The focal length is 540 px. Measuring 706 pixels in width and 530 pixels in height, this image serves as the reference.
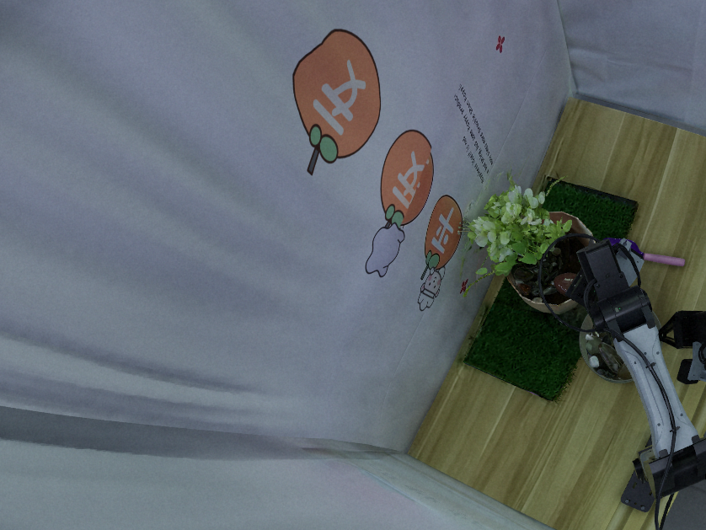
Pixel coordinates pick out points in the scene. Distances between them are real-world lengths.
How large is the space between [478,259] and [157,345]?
810 millimetres

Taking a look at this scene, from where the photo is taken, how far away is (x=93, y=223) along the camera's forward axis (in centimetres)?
38.4

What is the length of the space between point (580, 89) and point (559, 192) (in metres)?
0.318

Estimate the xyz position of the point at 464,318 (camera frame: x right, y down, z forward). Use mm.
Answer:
(252, 121, 1201)

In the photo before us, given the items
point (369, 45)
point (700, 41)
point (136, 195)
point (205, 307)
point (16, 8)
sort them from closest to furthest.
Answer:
point (16, 8) < point (136, 195) < point (205, 307) < point (369, 45) < point (700, 41)

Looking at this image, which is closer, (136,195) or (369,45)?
(136,195)

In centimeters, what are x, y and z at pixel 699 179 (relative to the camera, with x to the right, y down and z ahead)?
(82.8, -19.7, 109.6)

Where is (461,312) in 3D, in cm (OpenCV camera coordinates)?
(23.7, 10.5, 116.8)

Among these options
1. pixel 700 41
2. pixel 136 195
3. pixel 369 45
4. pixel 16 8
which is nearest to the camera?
pixel 16 8

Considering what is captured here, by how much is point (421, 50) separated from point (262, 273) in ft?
1.166

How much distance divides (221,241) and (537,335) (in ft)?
2.834

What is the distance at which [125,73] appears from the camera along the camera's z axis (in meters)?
0.368

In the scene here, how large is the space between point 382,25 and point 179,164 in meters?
0.308

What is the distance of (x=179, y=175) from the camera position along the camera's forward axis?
43.8 cm

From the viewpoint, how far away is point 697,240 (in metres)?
1.063

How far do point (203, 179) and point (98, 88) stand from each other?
0.134 metres

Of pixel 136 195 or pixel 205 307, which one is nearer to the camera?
pixel 136 195

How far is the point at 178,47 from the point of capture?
37.9cm

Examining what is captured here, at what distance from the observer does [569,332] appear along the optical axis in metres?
1.134

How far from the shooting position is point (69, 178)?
35.3 cm

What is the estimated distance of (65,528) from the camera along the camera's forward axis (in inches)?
12.03

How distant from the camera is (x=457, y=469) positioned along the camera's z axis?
3.782ft

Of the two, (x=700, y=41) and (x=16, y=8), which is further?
(x=700, y=41)
